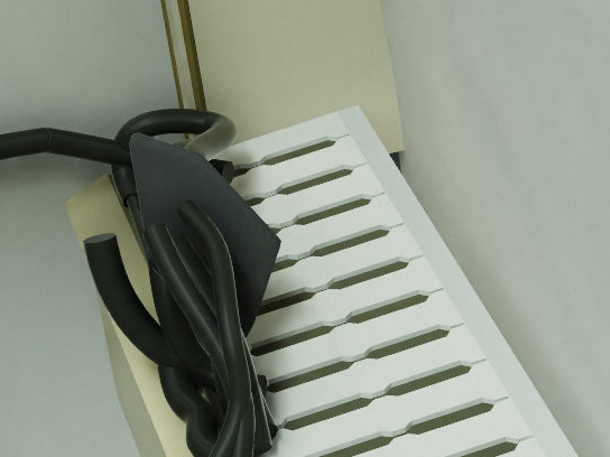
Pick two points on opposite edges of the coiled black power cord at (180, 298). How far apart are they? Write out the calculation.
Physical span ≈ 3.0 cm
Edge pixels: (116, 324), (274, 261)
Apparent span = √((274 - 116)² + (324 - 261)²) = 170 px
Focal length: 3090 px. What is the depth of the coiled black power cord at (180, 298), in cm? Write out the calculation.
Depth = focal length · physical span / apparent span = 3090 · 3.0 / 170 = 54.5 cm
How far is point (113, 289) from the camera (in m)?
0.529
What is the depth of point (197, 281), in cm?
52.1
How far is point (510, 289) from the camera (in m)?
0.556
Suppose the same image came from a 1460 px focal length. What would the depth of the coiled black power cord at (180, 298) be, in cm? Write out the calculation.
Depth = focal length · physical span / apparent span = 1460 · 3.0 / 170 = 25.8 cm
